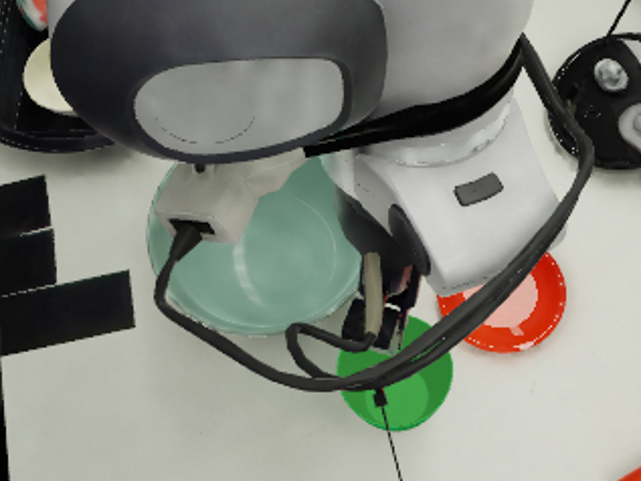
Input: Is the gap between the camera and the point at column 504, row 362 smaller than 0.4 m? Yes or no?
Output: No
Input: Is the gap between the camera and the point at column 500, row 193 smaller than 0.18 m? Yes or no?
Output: No
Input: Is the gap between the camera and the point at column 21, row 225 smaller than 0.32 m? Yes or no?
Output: No
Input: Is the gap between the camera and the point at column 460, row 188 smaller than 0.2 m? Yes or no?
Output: No
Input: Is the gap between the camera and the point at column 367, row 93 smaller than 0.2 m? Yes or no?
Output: No
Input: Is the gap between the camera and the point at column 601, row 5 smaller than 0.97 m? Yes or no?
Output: Yes
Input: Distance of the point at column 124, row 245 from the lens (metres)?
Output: 0.682 m
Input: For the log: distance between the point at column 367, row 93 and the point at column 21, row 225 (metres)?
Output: 0.490 m
